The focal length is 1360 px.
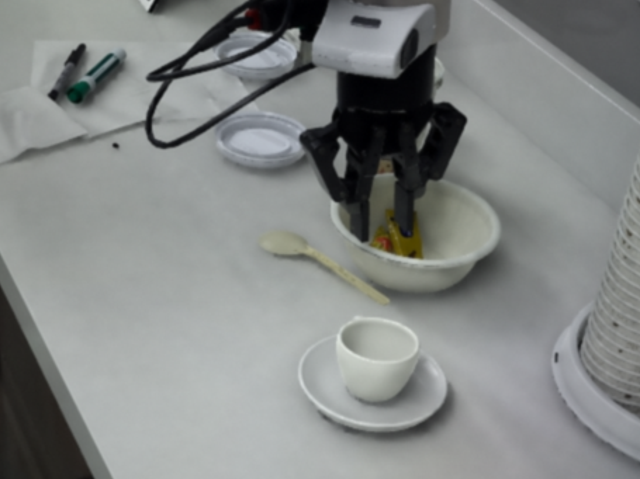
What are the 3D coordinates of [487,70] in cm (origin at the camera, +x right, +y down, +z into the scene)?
(18.9, -19.0, 153.1)

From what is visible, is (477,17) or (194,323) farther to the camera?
(477,17)

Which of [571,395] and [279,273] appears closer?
[571,395]

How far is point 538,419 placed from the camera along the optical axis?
3.535ft

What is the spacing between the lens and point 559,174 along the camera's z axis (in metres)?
1.418

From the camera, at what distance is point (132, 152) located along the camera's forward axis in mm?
1369

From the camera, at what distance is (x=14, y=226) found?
4.048 ft

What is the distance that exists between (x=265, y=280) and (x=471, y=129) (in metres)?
0.387

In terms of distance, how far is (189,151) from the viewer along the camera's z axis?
1383 mm

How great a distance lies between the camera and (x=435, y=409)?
1.043m

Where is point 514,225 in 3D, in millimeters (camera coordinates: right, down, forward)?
(189, -14, 1323)

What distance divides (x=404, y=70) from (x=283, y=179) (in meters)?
0.375

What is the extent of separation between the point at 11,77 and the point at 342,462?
680 millimetres

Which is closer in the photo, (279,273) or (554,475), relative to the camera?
(554,475)

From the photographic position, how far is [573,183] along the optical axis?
1.406 m

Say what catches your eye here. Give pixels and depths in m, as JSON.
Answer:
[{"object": "white round tray", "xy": [581, 392], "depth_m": 1.076}, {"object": "cream plastic spoon", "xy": [277, 239], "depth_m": 1.242}, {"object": "small white cup", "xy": [367, 374], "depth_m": 1.026}]

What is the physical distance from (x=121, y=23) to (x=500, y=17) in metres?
0.457

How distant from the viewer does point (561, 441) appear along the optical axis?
3.468 ft
